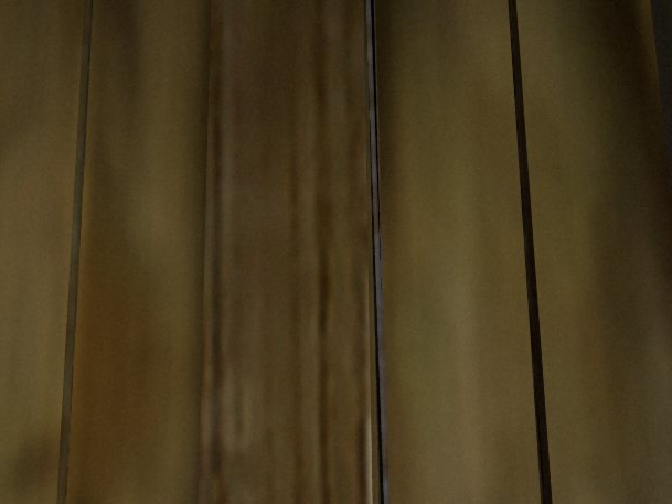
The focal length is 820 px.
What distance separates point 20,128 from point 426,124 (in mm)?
90

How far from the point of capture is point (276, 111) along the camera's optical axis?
164 millimetres

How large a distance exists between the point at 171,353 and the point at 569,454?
0.084m

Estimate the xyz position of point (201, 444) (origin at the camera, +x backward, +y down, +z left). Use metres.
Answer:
(-0.151, 0.036, 0.025)

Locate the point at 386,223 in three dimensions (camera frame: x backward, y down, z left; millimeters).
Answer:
(-177, -6, -11)

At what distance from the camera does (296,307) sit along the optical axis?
0.156 m

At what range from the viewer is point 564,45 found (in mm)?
186

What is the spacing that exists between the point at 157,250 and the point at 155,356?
0.074ft

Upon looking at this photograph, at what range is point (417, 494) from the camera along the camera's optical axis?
0.165 meters

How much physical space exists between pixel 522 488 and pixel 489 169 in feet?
0.220

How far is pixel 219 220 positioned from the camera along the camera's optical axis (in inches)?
6.28

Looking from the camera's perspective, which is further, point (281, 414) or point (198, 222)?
point (198, 222)

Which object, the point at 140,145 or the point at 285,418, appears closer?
the point at 285,418

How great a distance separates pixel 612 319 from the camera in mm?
173

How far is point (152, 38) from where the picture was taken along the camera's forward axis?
0.608 ft

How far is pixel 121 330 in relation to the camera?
6.74 inches

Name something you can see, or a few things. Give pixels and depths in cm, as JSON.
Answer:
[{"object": "light brown wooden stick", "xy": [284, 51], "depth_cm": 16.7}]
